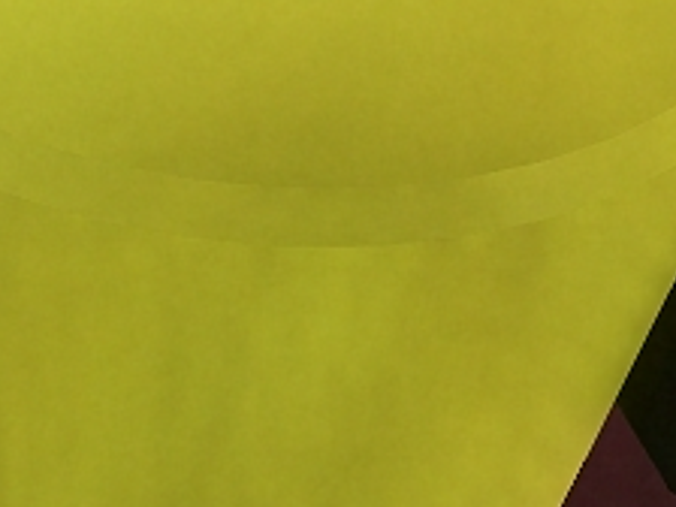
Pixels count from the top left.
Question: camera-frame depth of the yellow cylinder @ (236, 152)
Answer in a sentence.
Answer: The range from the camera to the yellow cylinder @ (236, 152) is 0.021 meters.

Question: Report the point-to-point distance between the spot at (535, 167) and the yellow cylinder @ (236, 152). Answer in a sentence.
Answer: The vector from the spot at (535, 167) to the yellow cylinder @ (236, 152) has a length of 0.005 meters.

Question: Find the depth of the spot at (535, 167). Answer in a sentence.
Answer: As far as I can tell, the spot at (535, 167) is 0.021 meters from the camera.

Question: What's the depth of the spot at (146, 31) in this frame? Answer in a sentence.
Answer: In this image, the depth of the spot at (146, 31) is roughly 0.023 meters.

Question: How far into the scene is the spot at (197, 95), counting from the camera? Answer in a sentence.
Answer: The picture puts the spot at (197, 95) at a depth of 0.022 meters.

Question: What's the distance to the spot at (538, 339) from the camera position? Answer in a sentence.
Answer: The distance between the lens and the spot at (538, 339) is 0.025 meters.

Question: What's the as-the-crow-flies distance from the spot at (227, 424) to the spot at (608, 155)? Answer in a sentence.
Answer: The spot at (608, 155) lies at a distance from the spot at (227, 424) of about 0.009 meters.

